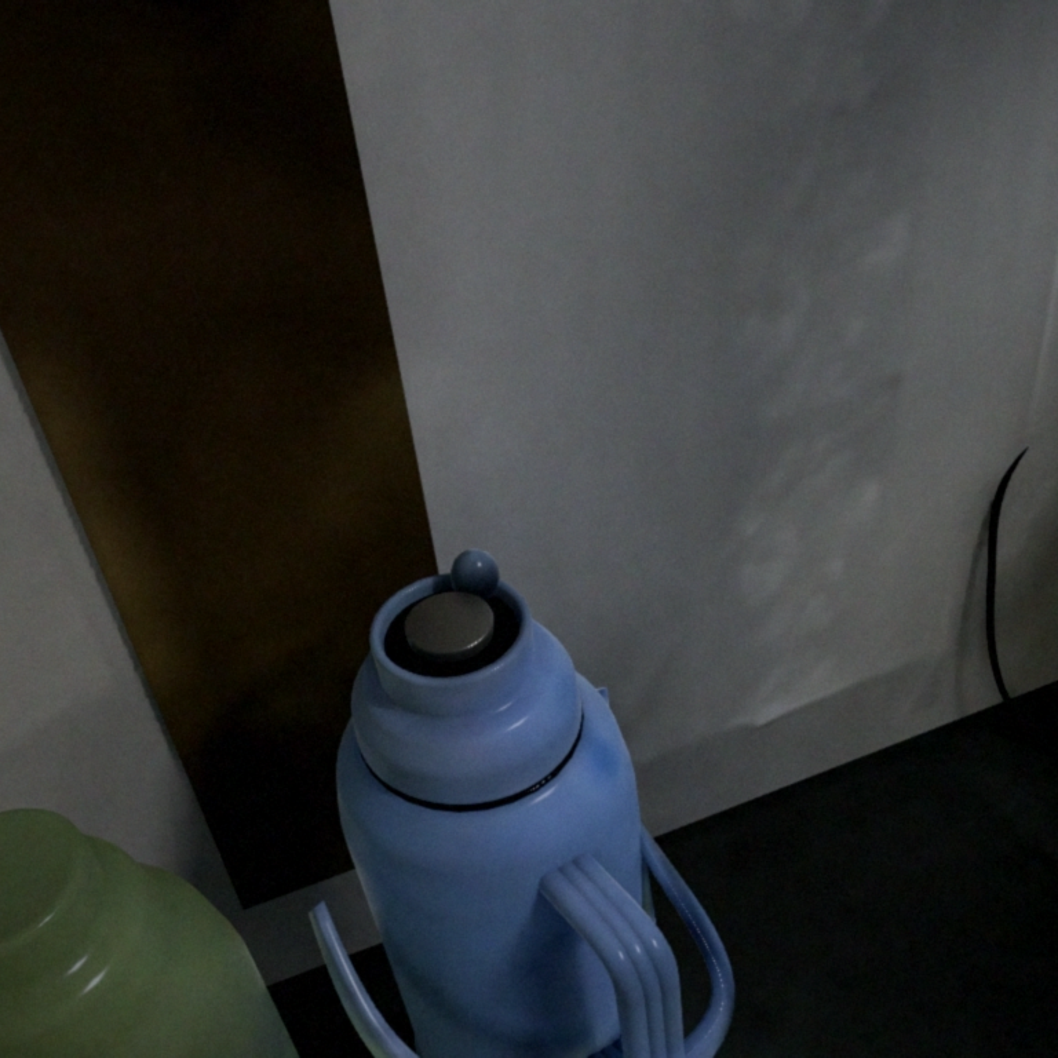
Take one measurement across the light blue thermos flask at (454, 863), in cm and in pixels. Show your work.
True size ≈ 16.8 cm
Edge pixels: (313, 927), (636, 782)
Size in pixels = √((636 - 313)² + (927 - 782)²) = 354 px
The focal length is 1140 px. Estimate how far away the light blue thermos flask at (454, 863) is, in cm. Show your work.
Distance from the camera = focal length · true size / size in pixels = 1140 · 16.8 / 354 = 54.1 cm
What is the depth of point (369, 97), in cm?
50.8
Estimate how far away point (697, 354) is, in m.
0.640
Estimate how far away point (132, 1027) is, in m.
0.471
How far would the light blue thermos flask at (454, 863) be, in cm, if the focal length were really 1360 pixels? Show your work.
Distance from the camera = focal length · true size / size in pixels = 1360 · 16.8 / 354 = 64.5 cm
